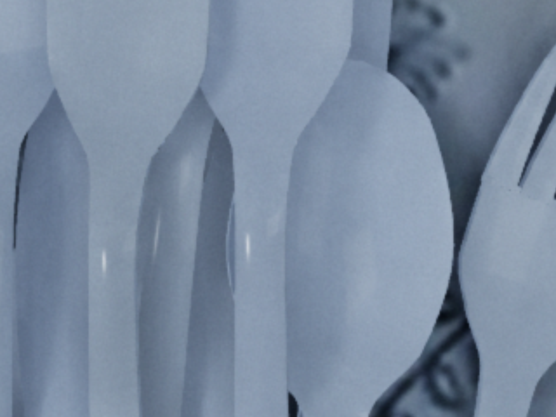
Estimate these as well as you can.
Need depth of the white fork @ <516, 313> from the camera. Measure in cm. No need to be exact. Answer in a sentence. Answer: It's 13 centimeters away.
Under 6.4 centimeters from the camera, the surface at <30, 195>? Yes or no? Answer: No.
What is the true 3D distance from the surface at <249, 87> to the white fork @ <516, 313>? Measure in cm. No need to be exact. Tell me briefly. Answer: Looks like 5 centimeters.
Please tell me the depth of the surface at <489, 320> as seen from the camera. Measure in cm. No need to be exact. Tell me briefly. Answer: Close to 12 centimeters.
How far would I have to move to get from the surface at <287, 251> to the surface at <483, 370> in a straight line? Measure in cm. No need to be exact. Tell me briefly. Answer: approx 3 centimeters
